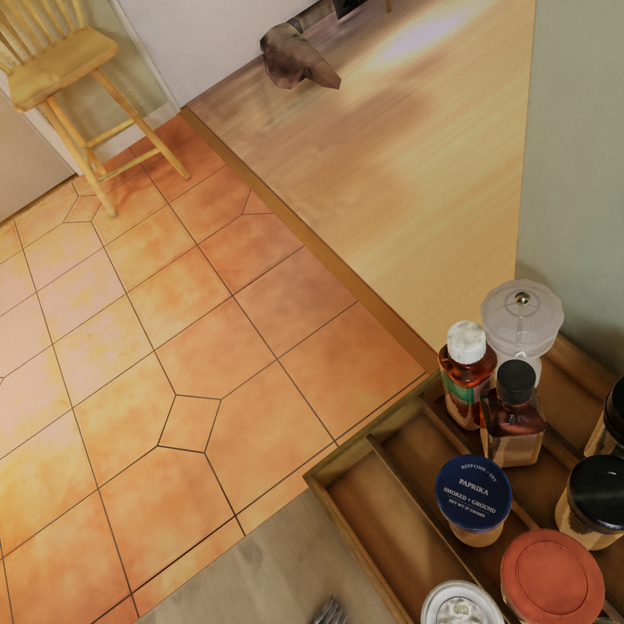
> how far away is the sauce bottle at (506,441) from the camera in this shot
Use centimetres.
Estimated at 38.3 cm.
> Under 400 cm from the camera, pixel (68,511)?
yes
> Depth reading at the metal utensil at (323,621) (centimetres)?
Approximately 42.0 cm.
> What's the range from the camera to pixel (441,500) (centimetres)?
Roughly 34.4 cm from the viewpoint.
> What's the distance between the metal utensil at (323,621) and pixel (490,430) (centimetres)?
Close to 21.9 cm.
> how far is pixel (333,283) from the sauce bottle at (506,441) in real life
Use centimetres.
I'd say 143.2 cm.
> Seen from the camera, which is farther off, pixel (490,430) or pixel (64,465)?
Pixel (64,465) is farther.
